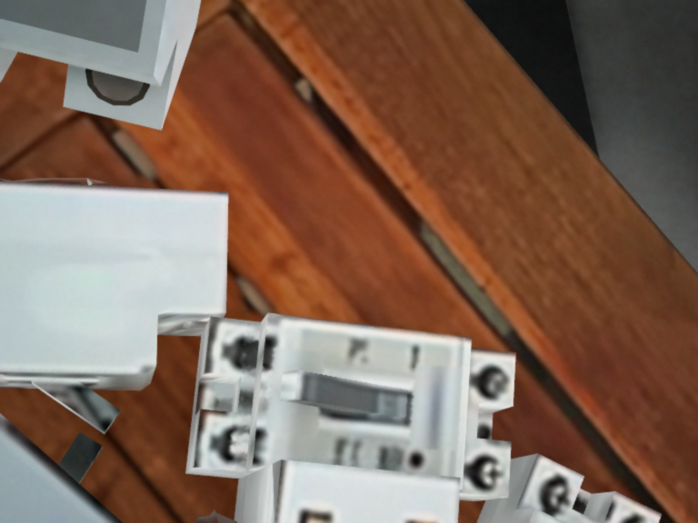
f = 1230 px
Between the white circuit breaker seen at (101, 316) and the surface at (409, 485), the one more in the foreground is the surface at (409, 485).
The image puts the surface at (417, 402) at a depth of 259mm.
The distance from the camera to the surface at (625, 139) is 690mm.
Along the camera's viewing axis, the surface at (531, 479) is 275mm out.
The surface at (205, 366) appears at a camera distance of 265mm.
Along the camera's viewing axis, the surface at (503, 445) is 274mm out.
The 3D distance between the white circuit breaker seen at (101, 316) and the surface at (625, 139) comes to 485mm.
As far as I can tell, the surface at (449, 339) is 263mm from the camera.
